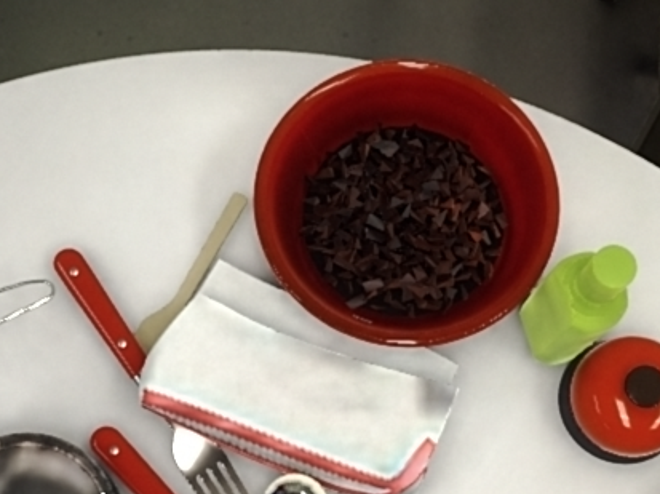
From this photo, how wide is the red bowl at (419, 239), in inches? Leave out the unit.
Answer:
6.4
